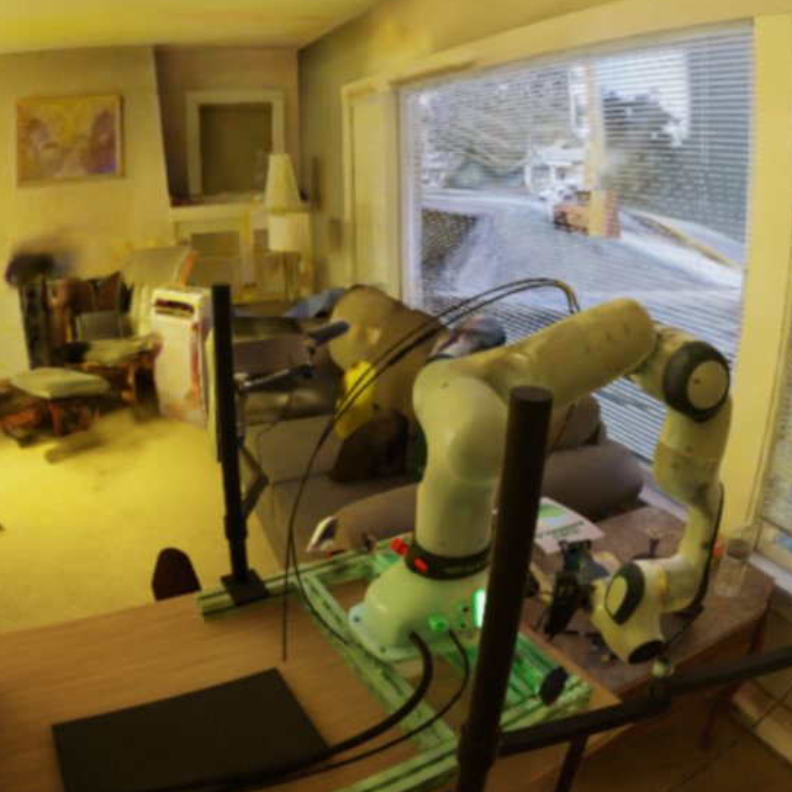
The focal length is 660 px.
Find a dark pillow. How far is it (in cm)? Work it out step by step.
Location: (356, 455)
Edges: (365, 482), (372, 417)
Size in the image = √((372 − 365)² + (482 − 417)²) = 65 px
Actual size ≈ 22.4 cm
Distance = focal length × actual size ÷ size in the image = 660 × 22.4 ÷ 65 = 227.4 cm
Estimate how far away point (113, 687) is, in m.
0.837
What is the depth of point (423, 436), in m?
2.083
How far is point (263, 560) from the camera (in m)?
2.492
